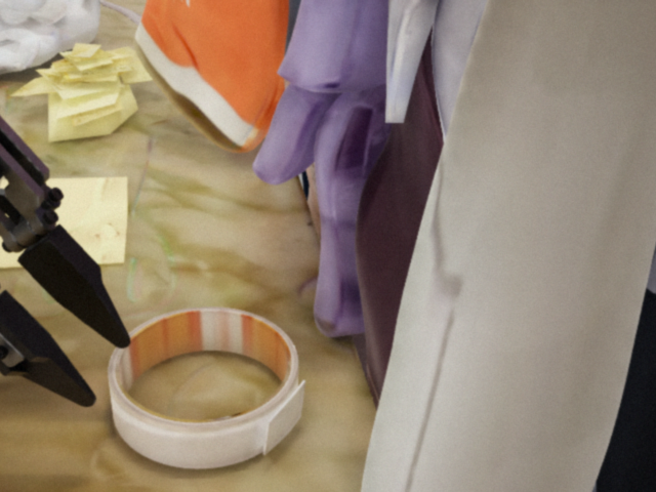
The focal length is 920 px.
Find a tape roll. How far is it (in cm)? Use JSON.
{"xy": [232, 324], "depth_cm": 45.7}
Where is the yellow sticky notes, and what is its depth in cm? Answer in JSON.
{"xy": [80, 119], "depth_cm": 65.2}
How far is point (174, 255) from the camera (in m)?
0.540
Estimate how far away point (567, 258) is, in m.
0.210
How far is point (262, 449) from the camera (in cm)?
40.7
